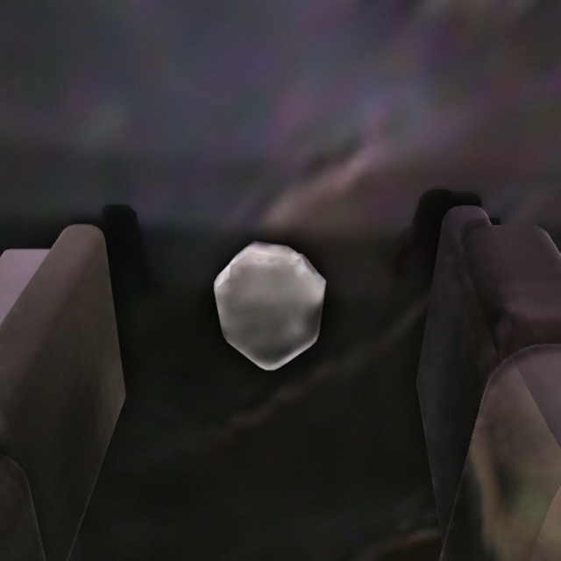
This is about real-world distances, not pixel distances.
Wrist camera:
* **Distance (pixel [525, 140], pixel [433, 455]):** 4 centimetres
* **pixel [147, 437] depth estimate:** 10 centimetres
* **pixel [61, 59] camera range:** 7 centimetres
